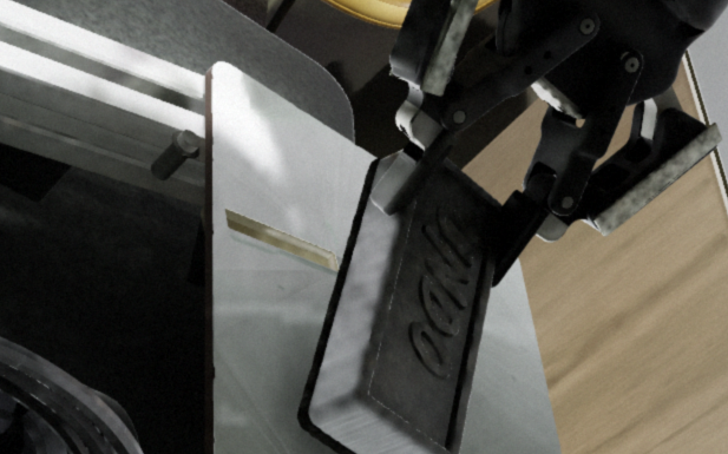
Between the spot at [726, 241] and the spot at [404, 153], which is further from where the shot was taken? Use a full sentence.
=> Of the spot at [404, 153] and the spot at [726, 241], the one sitting further away is the spot at [726, 241].
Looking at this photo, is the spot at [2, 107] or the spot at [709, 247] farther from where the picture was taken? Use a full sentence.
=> Depth comparison of the spot at [2, 107] and the spot at [709, 247]: the farther is the spot at [709, 247].
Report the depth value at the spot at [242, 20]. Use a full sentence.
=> From where the picture was taken, the spot at [242, 20] is about 761 millimetres away.
